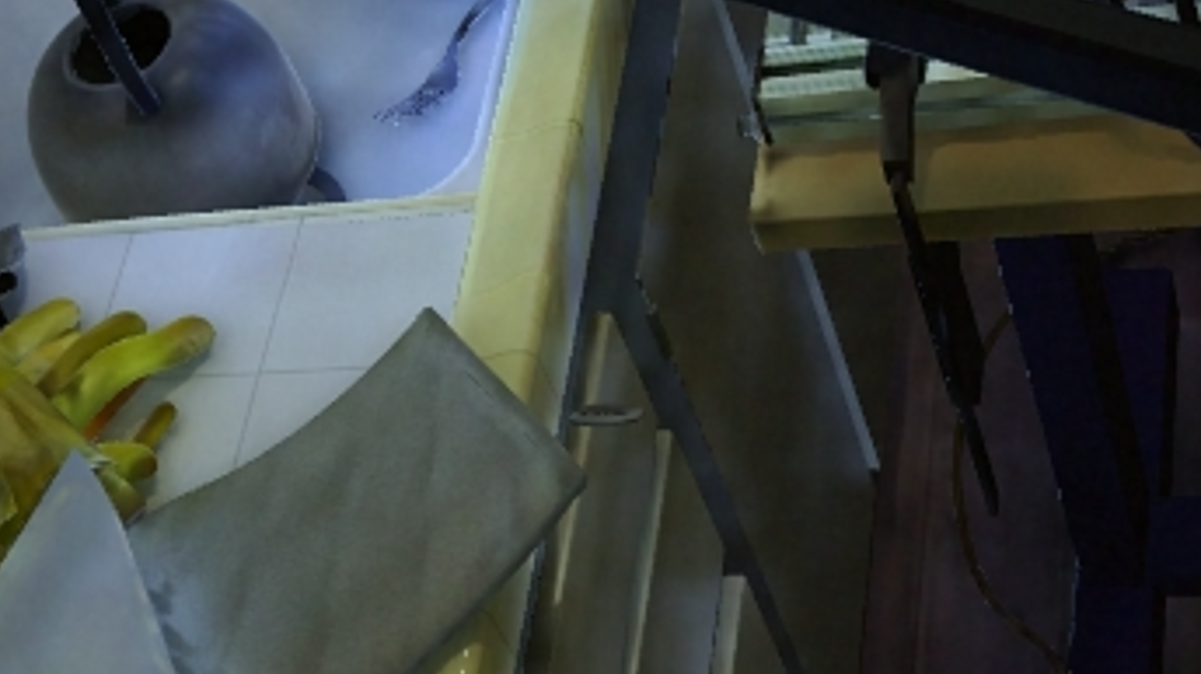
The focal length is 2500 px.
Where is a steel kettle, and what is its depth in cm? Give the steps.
Location: (179, 75)
Edges: (35, 70), (282, 49)
Size in pixels = sqrt((282 - 35)**2 + (70 - 49)**2) = 248 px
True size ~ 16.7 cm
Distance from the camera = focal length * true size / size in pixels = 2500 * 16.7 / 248 = 168.3 cm
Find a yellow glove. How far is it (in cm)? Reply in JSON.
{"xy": [29, 406], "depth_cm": 135.6}
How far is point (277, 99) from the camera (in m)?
1.678
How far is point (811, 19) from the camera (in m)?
0.723
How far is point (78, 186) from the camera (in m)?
1.662
